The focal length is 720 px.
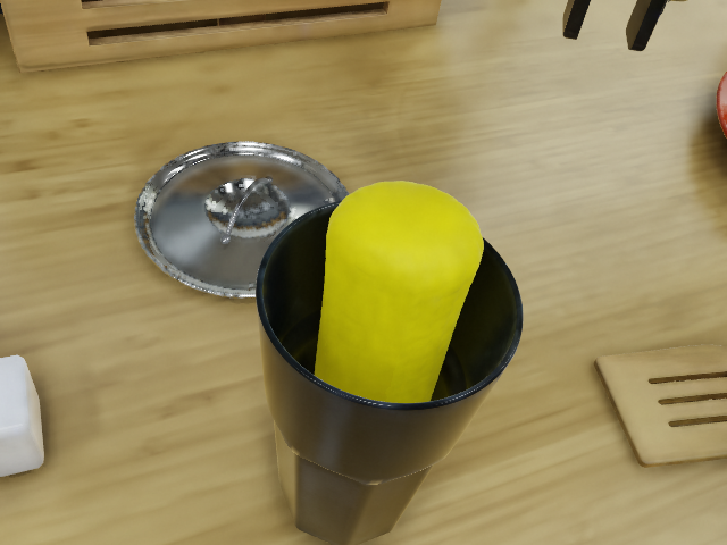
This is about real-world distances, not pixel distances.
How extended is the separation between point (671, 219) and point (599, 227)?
51 mm

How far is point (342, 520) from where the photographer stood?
25.9 cm

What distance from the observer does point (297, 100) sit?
1.548 feet

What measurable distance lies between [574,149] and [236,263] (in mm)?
244

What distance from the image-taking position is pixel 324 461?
21.5 centimetres

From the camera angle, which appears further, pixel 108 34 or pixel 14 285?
pixel 108 34

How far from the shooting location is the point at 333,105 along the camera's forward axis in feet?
1.554

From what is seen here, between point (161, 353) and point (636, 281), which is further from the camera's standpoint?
point (636, 281)

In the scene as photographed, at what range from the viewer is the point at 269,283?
0.701 feet

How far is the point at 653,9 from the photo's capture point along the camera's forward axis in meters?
0.329

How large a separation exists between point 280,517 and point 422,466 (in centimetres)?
9.8

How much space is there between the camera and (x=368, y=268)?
19.2 cm

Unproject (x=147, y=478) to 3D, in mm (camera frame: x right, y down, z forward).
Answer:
(-89, 84, 294)

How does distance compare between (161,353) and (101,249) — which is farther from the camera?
(101,249)

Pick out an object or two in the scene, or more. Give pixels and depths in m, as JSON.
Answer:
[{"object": "wooden slotted spatula", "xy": [673, 447], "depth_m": 0.329}]

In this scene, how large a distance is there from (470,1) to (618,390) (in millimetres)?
370

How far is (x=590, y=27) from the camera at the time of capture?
0.585 metres

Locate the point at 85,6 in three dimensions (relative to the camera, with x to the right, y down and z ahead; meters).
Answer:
(-0.171, -0.164, 0.441)
